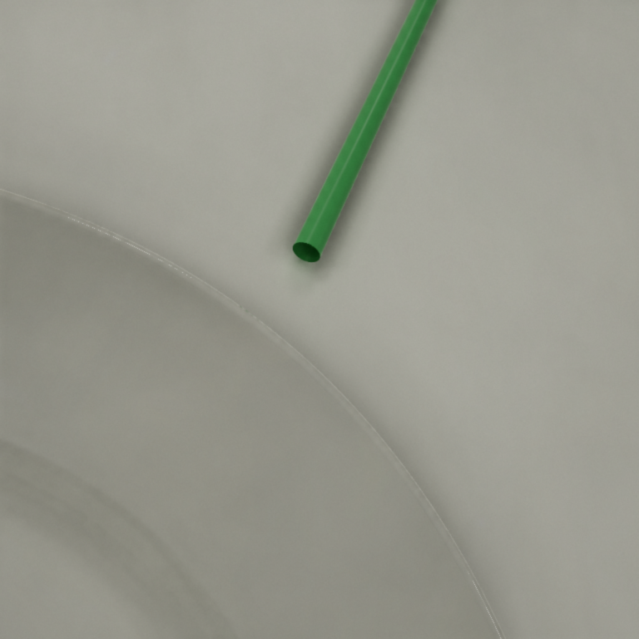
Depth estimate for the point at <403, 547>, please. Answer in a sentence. The point at <403, 547> sits 9.7 centimetres from the camera.
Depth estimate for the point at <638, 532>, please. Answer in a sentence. The point at <638, 532> sits 15.0 centimetres from the camera.
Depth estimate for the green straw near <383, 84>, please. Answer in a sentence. The green straw near <383, 84> sits 17.6 centimetres from the camera.
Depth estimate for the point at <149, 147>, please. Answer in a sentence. The point at <149, 147> sits 14.8 centimetres from the camera.
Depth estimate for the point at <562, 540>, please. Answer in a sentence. The point at <562, 540> sits 14.1 centimetres from the camera.
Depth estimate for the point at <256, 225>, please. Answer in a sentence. The point at <256, 225> sits 14.9 centimetres from the camera.
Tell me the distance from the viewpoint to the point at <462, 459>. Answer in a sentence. The camera sees the point at <462, 459> at a depth of 14.1 centimetres.
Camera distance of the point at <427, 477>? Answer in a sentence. The point at <427, 477> has a depth from the camera of 13.6 centimetres.
